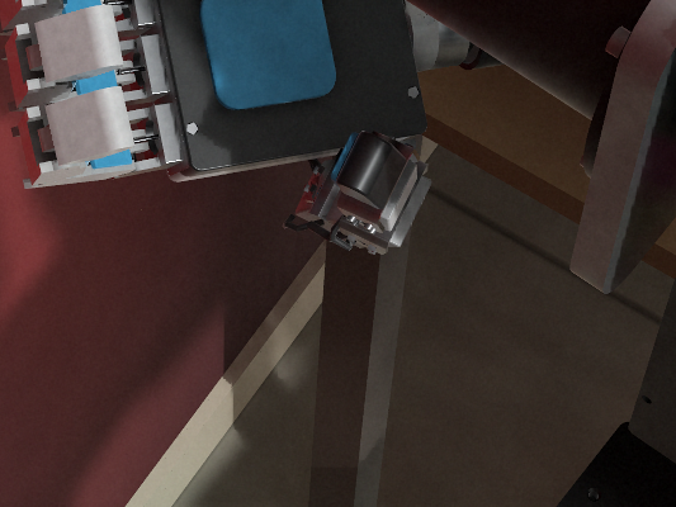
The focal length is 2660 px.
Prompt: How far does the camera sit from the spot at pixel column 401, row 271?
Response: 1.78 m

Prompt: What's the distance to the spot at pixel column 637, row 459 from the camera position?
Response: 1.77 m

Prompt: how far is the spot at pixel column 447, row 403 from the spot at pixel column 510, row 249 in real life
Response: 0.16 m

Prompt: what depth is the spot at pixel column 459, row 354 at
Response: 2.22 m

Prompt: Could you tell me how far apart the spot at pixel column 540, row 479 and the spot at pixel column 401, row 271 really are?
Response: 0.44 m

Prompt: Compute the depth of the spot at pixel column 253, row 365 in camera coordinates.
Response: 2.14 m

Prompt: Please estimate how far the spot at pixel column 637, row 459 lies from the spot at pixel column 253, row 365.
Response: 0.46 m

